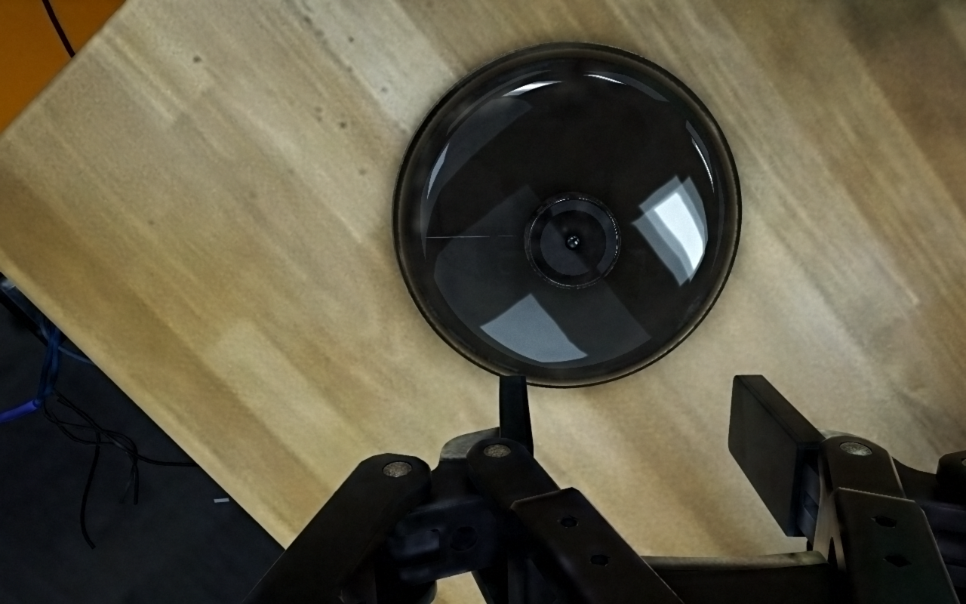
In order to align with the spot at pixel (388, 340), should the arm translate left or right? Left.
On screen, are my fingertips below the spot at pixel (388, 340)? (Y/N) Y.
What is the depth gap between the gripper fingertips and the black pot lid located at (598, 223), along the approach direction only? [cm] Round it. ~4 cm.
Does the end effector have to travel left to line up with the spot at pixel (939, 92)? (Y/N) N.
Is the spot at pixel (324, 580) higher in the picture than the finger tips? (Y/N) N.
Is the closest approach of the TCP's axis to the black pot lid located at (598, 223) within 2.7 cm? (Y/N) N.
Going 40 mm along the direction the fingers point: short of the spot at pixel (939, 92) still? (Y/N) Y.
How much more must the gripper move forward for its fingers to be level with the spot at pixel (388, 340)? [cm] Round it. ~8 cm.
